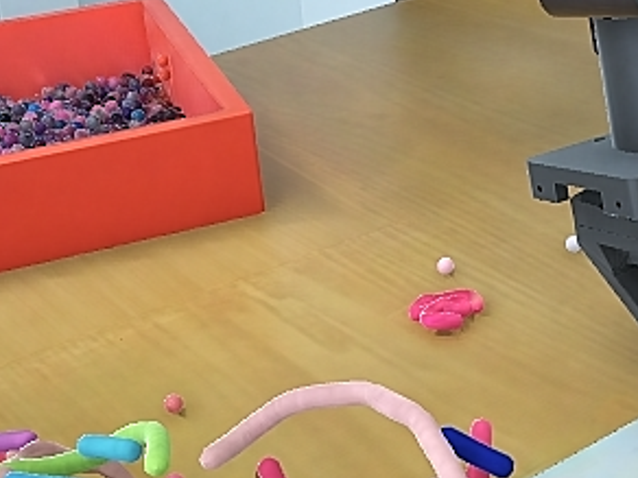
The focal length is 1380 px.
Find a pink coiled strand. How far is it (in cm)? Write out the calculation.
Location: (424, 306)
Endpoints: (408, 309), (480, 309)
Size in pixels = 480 − 408 = 72 px
Physical size ≈ 3.0 cm
Distance = focal length × physical size ÷ size in pixels = 1380 × 3.0 ÷ 72 = 57.5 cm
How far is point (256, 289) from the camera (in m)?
0.617
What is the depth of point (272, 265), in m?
0.637
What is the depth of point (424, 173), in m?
0.720
